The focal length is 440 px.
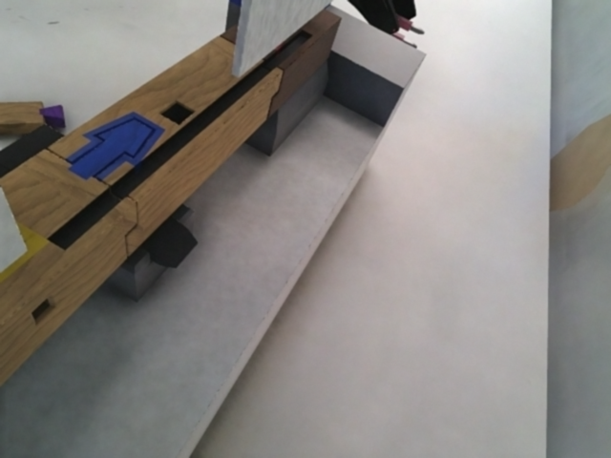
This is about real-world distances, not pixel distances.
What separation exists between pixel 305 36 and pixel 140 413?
194 millimetres

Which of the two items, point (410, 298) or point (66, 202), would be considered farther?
point (410, 298)

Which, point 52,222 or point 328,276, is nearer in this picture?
point 52,222

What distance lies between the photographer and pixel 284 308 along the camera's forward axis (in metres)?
0.28

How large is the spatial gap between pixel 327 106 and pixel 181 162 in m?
0.16

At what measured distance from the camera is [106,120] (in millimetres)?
159

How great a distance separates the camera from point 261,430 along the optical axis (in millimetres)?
236

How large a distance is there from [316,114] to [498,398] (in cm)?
21.7

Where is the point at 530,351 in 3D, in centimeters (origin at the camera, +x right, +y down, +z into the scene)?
(16.0, 8.7, 31.3)

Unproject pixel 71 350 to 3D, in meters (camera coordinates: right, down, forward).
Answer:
(-0.087, 0.045, 0.163)

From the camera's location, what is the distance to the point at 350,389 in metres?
0.26

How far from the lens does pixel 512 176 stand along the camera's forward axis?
43.2 cm

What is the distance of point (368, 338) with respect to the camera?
0.28 metres

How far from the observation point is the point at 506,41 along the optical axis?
62.0cm

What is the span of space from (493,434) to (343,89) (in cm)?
23.6

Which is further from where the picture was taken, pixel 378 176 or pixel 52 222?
pixel 378 176

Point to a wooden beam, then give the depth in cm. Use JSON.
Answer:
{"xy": [191, 119], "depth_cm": 17.0}

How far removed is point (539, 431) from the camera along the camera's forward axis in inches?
10.94
